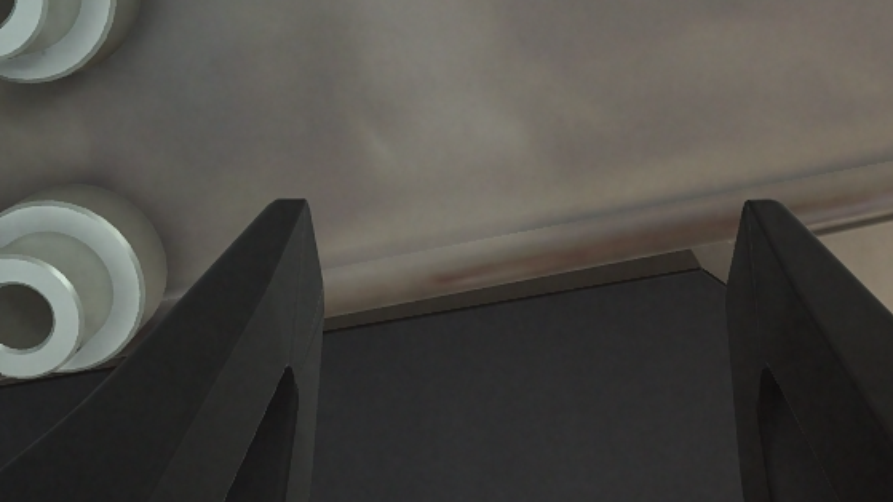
Input: Check whether pixel <35, 61> lies right of the TCP.
Output: no
Input: How far does the hand need to go straight ahead to be even with pixel <83, 317>? Tell me briefly.
Output: Looks like 3.4 centimetres.
Input: how far ahead of the gripper tips is pixel <139, 272> along its axis
Answer in a sentence.
Output: It's 4.7 centimetres.
Input: Please check if the fingers are aligned to pixel <83, 317> within 4 centimetres.
Output: no
Input: Forward distance along the gripper's axis, fingertips to pixel <35, 61>? Answer in a sentence.
Output: Pixel <35, 61> is 6.4 centimetres ahead.
